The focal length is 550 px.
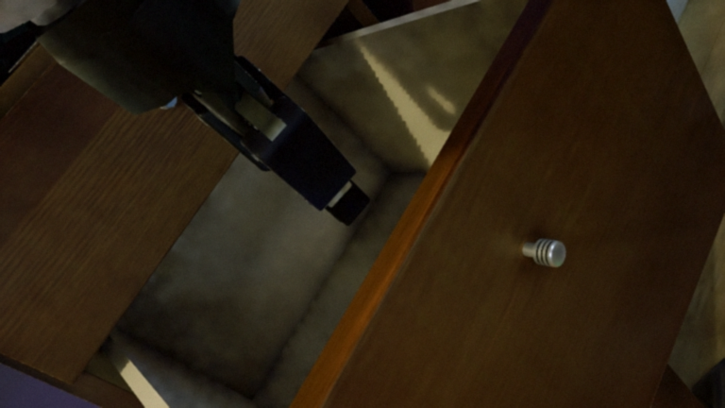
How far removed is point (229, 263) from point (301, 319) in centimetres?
10.6

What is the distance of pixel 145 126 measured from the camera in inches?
13.91

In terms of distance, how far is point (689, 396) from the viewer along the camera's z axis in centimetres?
84.8

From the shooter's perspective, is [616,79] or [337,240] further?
[337,240]

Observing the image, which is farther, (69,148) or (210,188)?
(210,188)

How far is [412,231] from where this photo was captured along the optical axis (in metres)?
0.21

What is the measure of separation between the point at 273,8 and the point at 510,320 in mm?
281

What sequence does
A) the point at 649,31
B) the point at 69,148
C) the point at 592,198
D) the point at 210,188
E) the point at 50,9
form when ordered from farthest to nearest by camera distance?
the point at 210,188, the point at 69,148, the point at 649,31, the point at 592,198, the point at 50,9

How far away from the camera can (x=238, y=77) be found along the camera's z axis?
230 millimetres

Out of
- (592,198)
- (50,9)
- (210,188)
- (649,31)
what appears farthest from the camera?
(210,188)

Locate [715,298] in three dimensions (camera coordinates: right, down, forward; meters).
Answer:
(0.687, 0.185, 1.069)

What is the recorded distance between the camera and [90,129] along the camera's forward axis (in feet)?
1.10

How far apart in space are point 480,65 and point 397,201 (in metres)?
0.23

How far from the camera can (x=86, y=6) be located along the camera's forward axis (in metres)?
0.19

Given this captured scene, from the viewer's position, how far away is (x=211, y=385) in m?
0.48

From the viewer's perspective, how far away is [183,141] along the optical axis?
1.208ft

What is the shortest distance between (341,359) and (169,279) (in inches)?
13.83

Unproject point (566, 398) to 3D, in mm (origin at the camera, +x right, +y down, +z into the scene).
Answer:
(104, 98, 278)

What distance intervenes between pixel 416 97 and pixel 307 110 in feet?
0.47

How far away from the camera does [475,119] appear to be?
0.756 feet

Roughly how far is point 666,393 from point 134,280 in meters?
0.78

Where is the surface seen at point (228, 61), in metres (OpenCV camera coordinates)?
(-0.055, -0.059, 0.227)

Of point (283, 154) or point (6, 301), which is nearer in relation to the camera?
point (283, 154)
